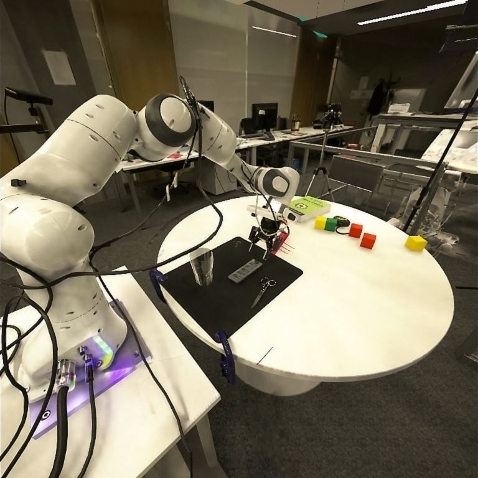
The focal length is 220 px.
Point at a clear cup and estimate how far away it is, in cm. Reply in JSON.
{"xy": [205, 272], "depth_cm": 74.1}
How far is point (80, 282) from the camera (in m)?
0.43
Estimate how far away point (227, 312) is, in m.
0.69
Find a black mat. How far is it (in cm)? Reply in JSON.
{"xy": [218, 307], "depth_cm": 70.4}
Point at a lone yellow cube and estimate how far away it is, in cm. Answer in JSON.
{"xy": [416, 240], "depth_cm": 94.2}
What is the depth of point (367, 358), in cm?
56.6
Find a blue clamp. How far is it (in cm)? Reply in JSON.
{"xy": [220, 336], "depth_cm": 58.3}
